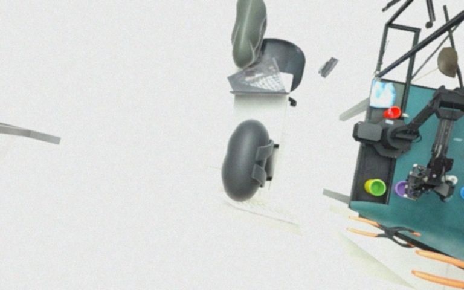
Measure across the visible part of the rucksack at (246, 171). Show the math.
Actual size ≈ 38.5 cm
Edges: (240, 201), (258, 120)
Size in the image = √((258 − 240)² + (201 − 120)²) = 83 px
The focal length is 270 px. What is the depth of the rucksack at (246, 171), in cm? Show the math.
Depth = focal length × actual size ÷ size in the image = 270 × 38.5 ÷ 83 = 125.2 cm
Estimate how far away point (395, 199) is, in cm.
141.7
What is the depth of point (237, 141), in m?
1.157
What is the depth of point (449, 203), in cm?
140.0
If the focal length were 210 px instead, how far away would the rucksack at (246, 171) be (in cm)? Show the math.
Depth = focal length × actual size ÷ size in the image = 210 × 38.5 ÷ 83 = 97.4 cm
